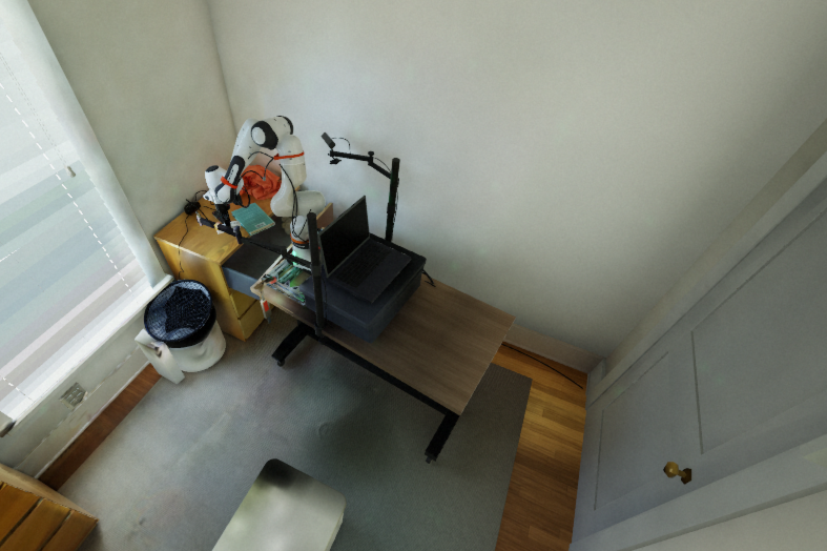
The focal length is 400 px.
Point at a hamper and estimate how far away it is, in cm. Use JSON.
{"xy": [194, 358], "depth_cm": 243.8}
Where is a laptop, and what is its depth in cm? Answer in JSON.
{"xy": [349, 256], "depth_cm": 190.5}
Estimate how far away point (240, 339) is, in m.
2.725
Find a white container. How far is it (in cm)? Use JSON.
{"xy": [163, 355], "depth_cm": 227.7}
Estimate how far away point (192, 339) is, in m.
2.275
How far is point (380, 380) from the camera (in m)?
2.540
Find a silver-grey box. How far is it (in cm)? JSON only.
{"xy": [292, 523], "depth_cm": 168.8}
